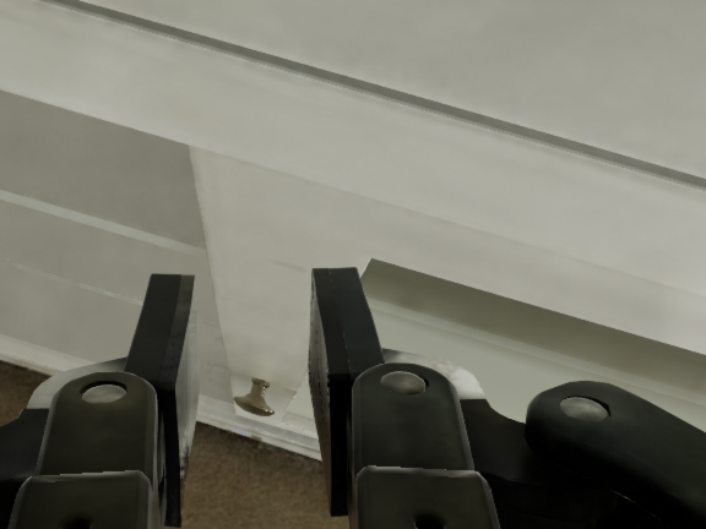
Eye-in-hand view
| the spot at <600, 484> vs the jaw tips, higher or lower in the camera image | Lower |
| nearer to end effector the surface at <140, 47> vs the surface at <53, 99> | The surface at <140, 47> |
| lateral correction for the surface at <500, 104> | Right |
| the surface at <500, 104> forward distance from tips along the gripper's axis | 8 millimetres |
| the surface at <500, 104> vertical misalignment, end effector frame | 35 millimetres up |
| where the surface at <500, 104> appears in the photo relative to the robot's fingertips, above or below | Above |
